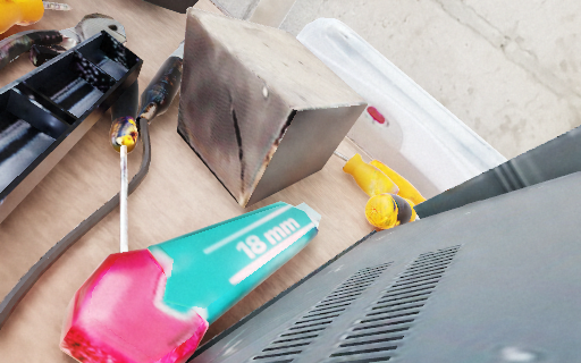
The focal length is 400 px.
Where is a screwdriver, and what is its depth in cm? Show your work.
Location: (368, 183)
Opposite edges: (356, 183), (372, 165)
Span in the image = √((372 − 356)² + (183 − 165)²) = 24 px
Physical span ≈ 2.1 cm
Depth = focal length × physical span / span in the image = 400 × 2.1 / 24 = 35.0 cm
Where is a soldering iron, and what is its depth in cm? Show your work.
Location: (158, 98)
Opposite edges: (152, 77), (176, 93)
Span in the image = √((176 − 152)² + (93 − 77)²) = 29 px
Physical span ≈ 1.7 cm
Depth = focal length × physical span / span in the image = 400 × 1.7 / 29 = 23.4 cm
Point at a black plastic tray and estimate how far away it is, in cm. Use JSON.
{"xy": [38, 144], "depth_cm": 16.0}
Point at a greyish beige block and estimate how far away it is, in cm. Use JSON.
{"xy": [268, 101], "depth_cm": 20.7}
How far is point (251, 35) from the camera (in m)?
0.248
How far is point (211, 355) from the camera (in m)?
0.141
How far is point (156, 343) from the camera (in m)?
0.124
